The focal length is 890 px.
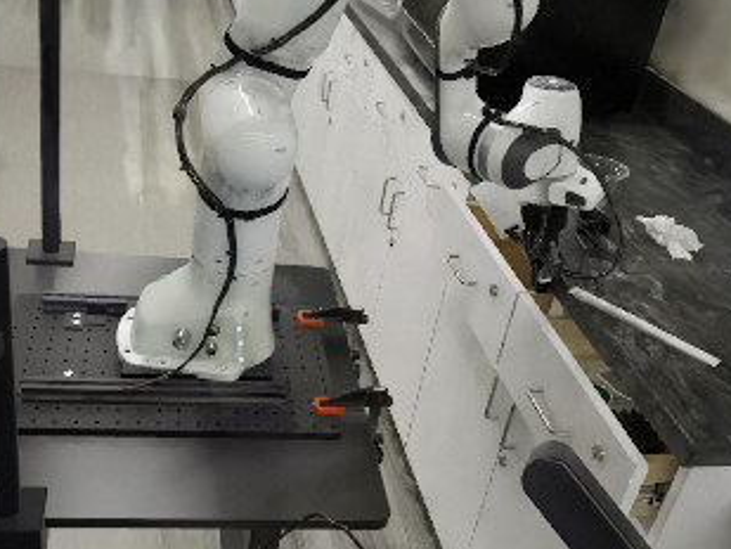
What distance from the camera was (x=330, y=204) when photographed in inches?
117.67

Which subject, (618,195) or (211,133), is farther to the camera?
(618,195)

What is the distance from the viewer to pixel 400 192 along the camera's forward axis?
7.316 feet

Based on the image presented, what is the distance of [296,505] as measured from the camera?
3.497 feet

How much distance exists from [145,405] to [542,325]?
2.035ft

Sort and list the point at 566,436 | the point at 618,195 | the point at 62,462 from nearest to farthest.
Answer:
the point at 62,462 < the point at 566,436 < the point at 618,195

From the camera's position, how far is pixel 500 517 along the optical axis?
1650 millimetres

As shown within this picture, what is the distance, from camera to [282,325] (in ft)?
4.491

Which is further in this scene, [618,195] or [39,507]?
[618,195]

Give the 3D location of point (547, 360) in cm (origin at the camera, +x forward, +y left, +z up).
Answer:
(137.2, -27.8, -13.2)

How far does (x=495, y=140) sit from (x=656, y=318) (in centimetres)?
39.2

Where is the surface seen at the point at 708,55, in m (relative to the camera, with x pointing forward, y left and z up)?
(2.083, -0.786, 0.502)

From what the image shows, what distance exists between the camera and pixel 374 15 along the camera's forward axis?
8.915 feet

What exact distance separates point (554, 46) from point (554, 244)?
0.827 m

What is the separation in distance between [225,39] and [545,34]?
3.775 ft

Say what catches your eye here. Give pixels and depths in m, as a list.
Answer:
- cabinet door [419, 308]: 2.104 m

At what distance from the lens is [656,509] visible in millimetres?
1244

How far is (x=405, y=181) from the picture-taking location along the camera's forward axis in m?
2.232
